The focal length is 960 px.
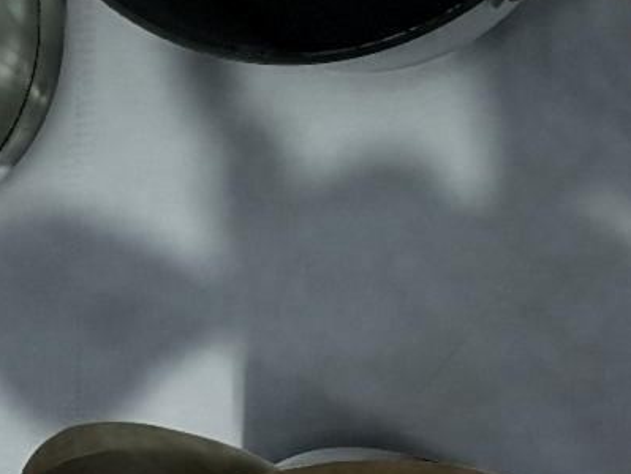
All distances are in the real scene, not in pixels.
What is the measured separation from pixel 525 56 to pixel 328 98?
0.243 ft

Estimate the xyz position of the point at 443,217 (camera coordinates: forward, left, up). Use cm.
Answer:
(35.6, -4.8, 0.7)

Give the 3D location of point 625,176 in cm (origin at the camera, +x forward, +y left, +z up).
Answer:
(34.2, -11.1, 2.2)

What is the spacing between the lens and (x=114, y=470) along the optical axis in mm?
108

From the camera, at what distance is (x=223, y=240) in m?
0.38

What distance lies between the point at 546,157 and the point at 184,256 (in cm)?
14.4

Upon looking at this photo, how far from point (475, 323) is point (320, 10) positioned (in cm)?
12.9

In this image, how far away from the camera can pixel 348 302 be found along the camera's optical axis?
0.37 meters

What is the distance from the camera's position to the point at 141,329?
0.39 metres

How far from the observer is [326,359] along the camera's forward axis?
1.209 ft

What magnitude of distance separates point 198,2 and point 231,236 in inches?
3.54

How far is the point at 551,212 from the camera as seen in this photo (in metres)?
0.35

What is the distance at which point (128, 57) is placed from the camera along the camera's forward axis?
1.250 feet

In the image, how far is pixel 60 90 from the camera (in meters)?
0.39

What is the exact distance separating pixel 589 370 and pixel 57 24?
9.49 inches

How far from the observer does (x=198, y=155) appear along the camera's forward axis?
37.7 cm

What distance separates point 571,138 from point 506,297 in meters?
0.06

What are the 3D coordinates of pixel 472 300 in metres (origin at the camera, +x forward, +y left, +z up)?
(0.355, -0.058, -0.024)
